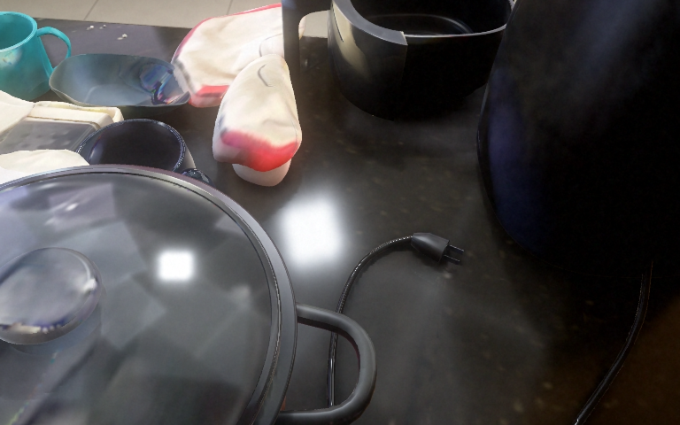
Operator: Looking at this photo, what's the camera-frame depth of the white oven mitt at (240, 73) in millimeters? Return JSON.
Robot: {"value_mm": 529}
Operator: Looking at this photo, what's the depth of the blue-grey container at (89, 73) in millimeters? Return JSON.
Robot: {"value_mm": 562}
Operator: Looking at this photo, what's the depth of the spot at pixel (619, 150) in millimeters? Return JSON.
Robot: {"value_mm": 328}
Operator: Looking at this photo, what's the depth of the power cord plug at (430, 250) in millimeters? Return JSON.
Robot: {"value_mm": 435}
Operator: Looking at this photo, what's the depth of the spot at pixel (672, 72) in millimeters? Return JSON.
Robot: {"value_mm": 289}
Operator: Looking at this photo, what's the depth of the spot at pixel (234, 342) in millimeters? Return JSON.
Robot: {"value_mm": 222}
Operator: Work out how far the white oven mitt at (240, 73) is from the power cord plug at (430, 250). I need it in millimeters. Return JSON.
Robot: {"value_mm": 266}
